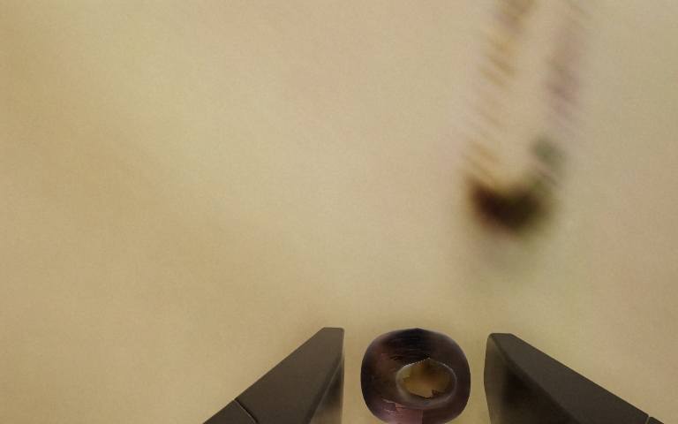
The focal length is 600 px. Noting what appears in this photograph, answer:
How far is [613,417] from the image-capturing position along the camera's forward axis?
0.238ft

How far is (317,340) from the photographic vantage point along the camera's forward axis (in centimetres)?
9.9

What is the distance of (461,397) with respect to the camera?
3.81 inches

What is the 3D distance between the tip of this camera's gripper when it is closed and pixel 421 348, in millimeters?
13

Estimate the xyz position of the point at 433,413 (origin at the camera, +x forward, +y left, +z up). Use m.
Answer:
(0.094, -0.015, -0.032)

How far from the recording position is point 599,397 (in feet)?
0.26

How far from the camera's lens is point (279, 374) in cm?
8.4

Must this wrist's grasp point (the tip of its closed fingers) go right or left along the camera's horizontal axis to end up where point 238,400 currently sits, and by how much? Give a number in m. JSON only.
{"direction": "left", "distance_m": 0.024}

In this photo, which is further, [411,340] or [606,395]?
[411,340]

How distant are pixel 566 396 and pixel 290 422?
0.120 feet

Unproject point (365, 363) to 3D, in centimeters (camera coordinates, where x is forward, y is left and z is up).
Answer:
(9.7, -0.4, -2.5)

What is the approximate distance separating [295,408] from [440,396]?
0.02 m

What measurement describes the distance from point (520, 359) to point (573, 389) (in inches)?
0.48

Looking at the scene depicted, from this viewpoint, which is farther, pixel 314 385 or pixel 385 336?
pixel 385 336

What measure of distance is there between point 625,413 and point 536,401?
0.038 ft

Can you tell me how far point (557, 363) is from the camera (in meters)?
0.09

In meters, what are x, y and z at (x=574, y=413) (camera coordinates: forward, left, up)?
(0.073, -0.029, -0.025)

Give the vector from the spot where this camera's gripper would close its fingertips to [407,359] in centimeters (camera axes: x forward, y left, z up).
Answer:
(-1.6, 0.1, 0.4)

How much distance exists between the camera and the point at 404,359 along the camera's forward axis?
0.09 metres

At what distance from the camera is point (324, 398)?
7.9cm

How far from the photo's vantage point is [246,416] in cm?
7.1
